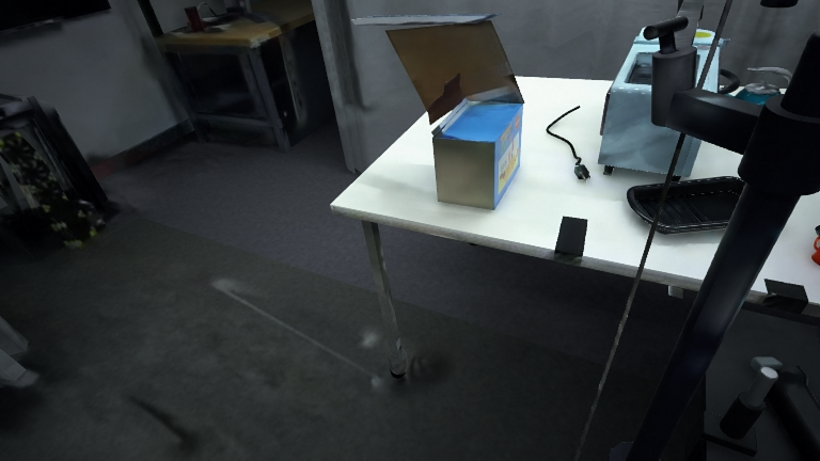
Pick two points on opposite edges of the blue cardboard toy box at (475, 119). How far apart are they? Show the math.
Real size ≈ 42.1 cm
Edges: (425, 14), (508, 187)
Size in the image = √((508 − 425)² + (187 − 14)²) = 192 px
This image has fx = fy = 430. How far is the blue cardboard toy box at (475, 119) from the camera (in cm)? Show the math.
Distance = focal length × real size / size in the image = 430 × 42.1 / 192 = 94.3 cm
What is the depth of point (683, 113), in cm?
28.9
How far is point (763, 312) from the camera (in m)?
1.56
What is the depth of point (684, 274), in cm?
71.6
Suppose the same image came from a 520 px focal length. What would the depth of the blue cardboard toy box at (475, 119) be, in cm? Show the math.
Distance = focal length × real size / size in the image = 520 × 42.1 / 192 = 114.0 cm
